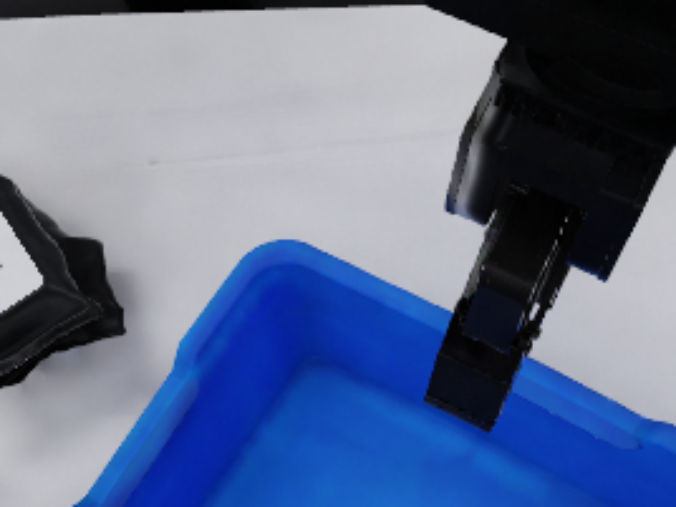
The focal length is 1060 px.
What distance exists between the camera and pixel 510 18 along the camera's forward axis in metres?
0.269

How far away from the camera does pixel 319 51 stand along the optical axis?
25.44 inches

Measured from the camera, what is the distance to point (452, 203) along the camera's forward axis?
0.995ft

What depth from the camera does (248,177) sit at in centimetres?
61.3

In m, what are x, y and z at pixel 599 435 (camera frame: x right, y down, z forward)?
(0.113, 0.079, 0.452)

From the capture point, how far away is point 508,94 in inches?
11.00

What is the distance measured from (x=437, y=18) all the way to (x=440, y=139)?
0.085 meters

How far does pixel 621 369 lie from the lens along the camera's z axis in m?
0.534

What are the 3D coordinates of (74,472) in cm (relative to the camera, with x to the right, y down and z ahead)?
(-13.7, 11.5, 54.8)

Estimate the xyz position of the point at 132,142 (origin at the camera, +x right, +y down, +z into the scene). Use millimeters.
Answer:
(-122, -65, 635)

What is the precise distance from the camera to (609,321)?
546mm

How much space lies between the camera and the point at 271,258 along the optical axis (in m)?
0.496

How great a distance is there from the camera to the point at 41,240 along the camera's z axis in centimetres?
54.2
